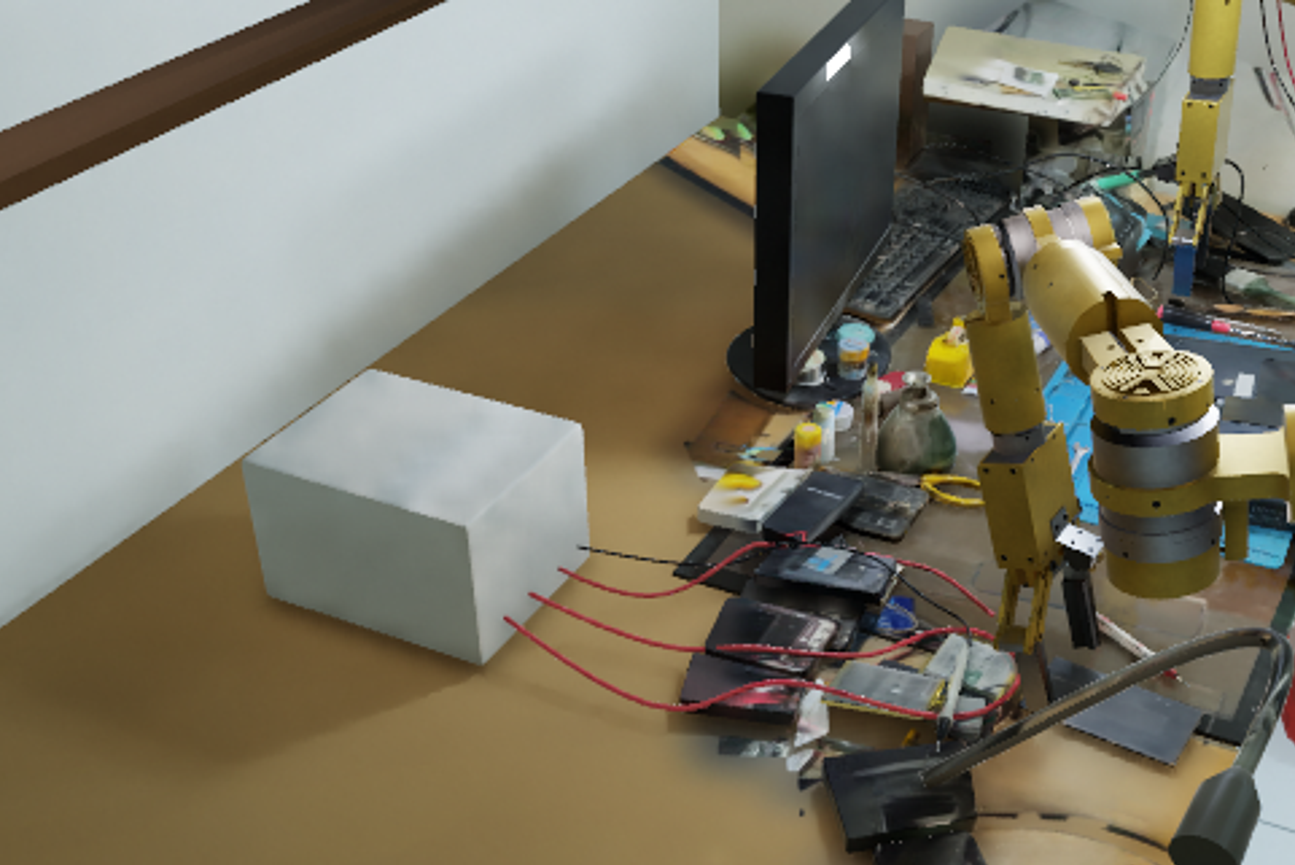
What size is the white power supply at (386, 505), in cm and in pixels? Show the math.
Physical size ≈ 32.2 cm
Edges: (242, 467), (586, 559)
Size in the image = √((586 − 242)² + (559 − 467)²) = 356 px
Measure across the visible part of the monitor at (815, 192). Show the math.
Physical size ≈ 40.4 cm
Edges: (806, 408), (822, 27)
Size in the image = √((822 − 806)² + (408 − 27)²) = 381 px
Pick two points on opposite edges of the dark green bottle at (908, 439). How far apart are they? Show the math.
Physical size ≈ 7.9 cm
Edges: (878, 438), (955, 443)
Size in the image = √((955 − 878)² + (443 − 438)²) = 77 px
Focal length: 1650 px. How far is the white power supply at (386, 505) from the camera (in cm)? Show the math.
Distance = focal length × physical size ÷ size in the image = 1650 × 32.2 ÷ 356 = 149.2 cm
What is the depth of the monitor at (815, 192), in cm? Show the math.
Distance = focal length × physical size ÷ size in the image = 1650 × 40.4 ÷ 381 = 175.0 cm
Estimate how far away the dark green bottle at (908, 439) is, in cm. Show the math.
Distance = focal length × physical size ÷ size in the image = 1650 × 7.9 ÷ 77 = 169.3 cm
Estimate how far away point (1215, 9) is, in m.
1.751
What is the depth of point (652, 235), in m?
2.213
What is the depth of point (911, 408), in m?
1.674
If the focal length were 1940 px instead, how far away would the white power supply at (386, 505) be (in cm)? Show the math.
Distance = focal length × physical size ÷ size in the image = 1940 × 32.2 ÷ 356 = 175.5 cm
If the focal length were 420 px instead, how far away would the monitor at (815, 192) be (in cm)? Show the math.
Distance = focal length × physical size ÷ size in the image = 420 × 40.4 ÷ 381 = 44.5 cm
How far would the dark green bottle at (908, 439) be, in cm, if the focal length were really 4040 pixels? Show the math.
Distance = focal length × physical size ÷ size in the image = 4040 × 7.9 ÷ 77 = 414.5 cm
